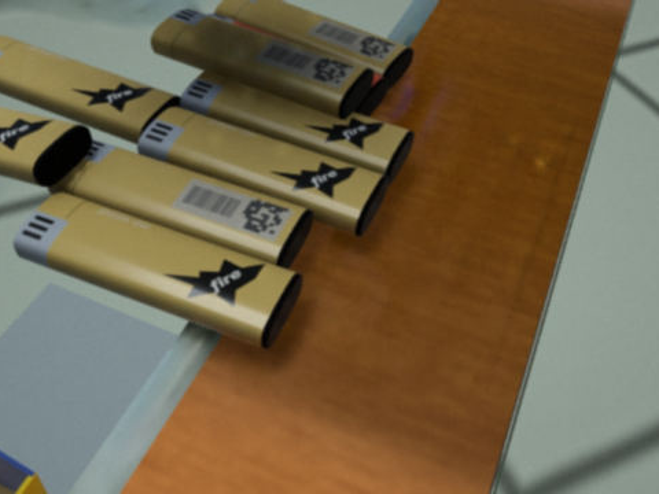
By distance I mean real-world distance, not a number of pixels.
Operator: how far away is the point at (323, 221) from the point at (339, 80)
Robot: 55 millimeters
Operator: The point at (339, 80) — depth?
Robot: 247 millimeters
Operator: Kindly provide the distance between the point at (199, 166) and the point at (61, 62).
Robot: 76 millimeters
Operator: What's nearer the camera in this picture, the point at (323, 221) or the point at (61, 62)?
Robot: the point at (323, 221)
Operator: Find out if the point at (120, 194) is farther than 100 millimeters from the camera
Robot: yep
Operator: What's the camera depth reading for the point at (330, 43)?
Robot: 281 millimeters
